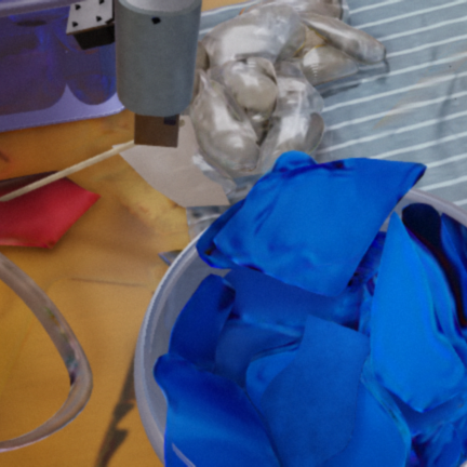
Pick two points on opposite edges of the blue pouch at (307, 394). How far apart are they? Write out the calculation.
Real span ≈ 5.5 cm
Edge pixels: (270, 382), (355, 410)
Span in pixels = √((355 − 270)² + (410 − 382)²) = 89 px
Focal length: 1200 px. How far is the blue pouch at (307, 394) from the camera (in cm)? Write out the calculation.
Distance from the camera = focal length × real span ÷ span in pixels = 1200 × 5.5 ÷ 89 = 74.2 cm
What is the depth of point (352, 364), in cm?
72.5
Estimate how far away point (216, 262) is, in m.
0.737
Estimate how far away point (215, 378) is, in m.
0.707
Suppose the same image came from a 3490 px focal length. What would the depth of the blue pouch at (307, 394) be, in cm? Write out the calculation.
Distance from the camera = focal length × real span ÷ span in pixels = 3490 × 5.5 ÷ 89 = 215.7 cm
